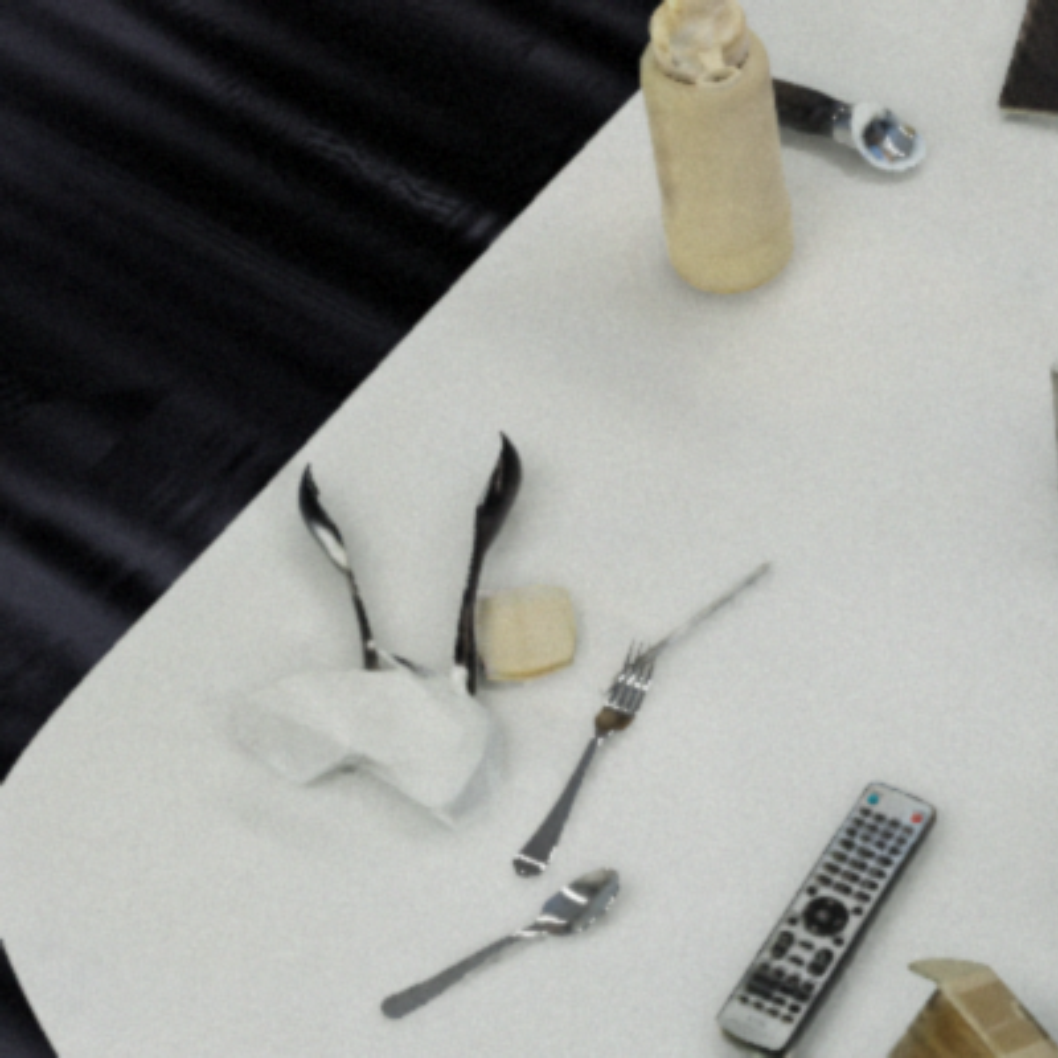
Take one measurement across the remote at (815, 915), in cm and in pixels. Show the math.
Actual span ≈ 5.4 cm
Opposite edges: (790, 899), (861, 945)
Span in pixels = √((861 - 790)² + (945 - 899)²) = 85 px
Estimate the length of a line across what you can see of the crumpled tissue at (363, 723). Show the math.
Actual span ≈ 17.0 cm
Opposite edges: (257, 693), (499, 762)
Span in pixels = √((499 - 257)² + (762 - 693)²) = 252 px
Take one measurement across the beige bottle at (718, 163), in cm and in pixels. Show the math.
Actual span ≈ 8.7 cm
Opposite edges: (656, 173), (780, 155)
Span in pixels = √((780 - 656)² + (173 - 155)²) = 125 px
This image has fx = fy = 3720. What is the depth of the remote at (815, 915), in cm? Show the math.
Distance from the camera = focal length × actual span / span in pixels = 3720 × 5.4 / 85 = 236.3 cm
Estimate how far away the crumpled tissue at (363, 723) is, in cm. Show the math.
Distance from the camera = focal length × actual span / span in pixels = 3720 × 17.0 / 252 = 251.0 cm
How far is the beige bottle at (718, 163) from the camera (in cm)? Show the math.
Distance from the camera = focal length × actual span / span in pixels = 3720 × 8.7 / 125 = 258.9 cm
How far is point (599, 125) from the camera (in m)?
3.804
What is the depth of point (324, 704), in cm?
241.7
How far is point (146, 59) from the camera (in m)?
3.915
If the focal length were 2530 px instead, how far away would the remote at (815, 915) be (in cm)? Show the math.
Distance from the camera = focal length × actual span / span in pixels = 2530 × 5.4 / 85 = 160.7 cm
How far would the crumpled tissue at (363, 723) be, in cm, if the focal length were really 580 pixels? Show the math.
Distance from the camera = focal length × actual span / span in pixels = 580 × 17.0 / 252 = 39.1 cm
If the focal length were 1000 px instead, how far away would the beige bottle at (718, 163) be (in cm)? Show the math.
Distance from the camera = focal length × actual span / span in pixels = 1000 × 8.7 / 125 = 69.6 cm
